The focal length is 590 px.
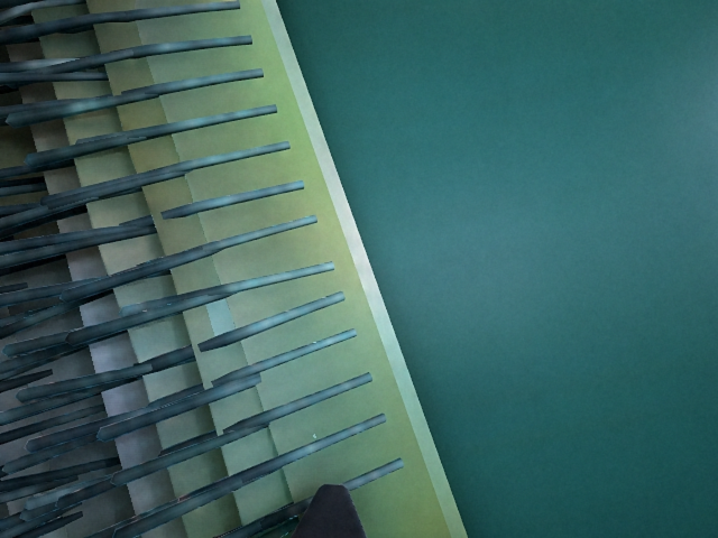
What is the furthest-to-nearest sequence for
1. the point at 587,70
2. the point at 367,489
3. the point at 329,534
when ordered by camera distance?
the point at 587,70 → the point at 367,489 → the point at 329,534

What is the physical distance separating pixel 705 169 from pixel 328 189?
8.4cm

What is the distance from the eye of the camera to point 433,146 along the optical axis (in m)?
0.13

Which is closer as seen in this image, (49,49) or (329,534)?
(329,534)

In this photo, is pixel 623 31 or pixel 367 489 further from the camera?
pixel 623 31

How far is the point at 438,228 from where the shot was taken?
0.13 meters

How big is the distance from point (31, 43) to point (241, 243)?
59 mm

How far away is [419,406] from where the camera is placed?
0.12 m

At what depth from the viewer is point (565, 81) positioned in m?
0.13

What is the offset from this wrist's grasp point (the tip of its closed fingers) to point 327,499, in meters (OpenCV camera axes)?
(0.000, -0.006, -0.010)

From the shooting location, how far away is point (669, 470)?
4.82 inches

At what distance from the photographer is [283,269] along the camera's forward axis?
0.389 feet

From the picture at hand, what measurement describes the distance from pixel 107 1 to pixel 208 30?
0.02 metres

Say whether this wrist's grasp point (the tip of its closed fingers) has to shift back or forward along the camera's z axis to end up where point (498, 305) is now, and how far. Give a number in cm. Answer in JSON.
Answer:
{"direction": "forward", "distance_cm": 2.0}

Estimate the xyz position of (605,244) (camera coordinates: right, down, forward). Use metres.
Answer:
(0.054, -0.005, 0.129)

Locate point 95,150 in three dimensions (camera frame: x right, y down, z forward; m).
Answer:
(-0.050, -0.022, 0.112)

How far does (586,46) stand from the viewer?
0.444 feet

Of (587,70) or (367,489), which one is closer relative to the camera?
(367,489)

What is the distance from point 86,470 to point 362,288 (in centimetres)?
6.1

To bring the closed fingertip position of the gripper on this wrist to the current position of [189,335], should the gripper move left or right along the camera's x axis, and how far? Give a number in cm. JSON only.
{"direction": "left", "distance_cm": 2.8}

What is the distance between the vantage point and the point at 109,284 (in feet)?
0.35

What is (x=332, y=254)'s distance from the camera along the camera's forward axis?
122mm

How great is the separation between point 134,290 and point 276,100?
5.0 centimetres

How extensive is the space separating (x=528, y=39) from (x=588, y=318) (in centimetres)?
6.5

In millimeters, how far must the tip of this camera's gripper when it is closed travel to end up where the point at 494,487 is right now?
35

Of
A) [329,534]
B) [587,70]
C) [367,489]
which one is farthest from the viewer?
[587,70]

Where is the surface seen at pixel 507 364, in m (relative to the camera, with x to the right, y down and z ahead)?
(0.031, 0.020, 0.125)
